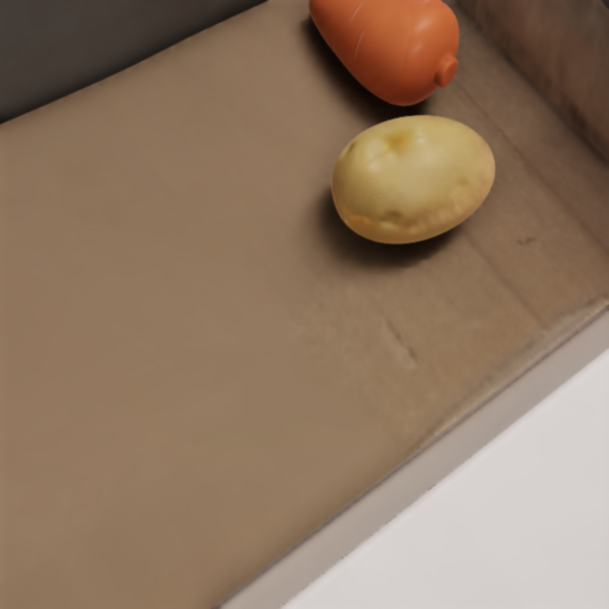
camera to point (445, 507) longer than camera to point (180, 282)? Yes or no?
no
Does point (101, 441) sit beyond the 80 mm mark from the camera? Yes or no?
yes
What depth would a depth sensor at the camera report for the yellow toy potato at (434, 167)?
Looks like 168 mm.
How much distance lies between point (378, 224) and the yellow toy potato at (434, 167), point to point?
20 mm or so.
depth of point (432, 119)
About 176 mm from the camera.
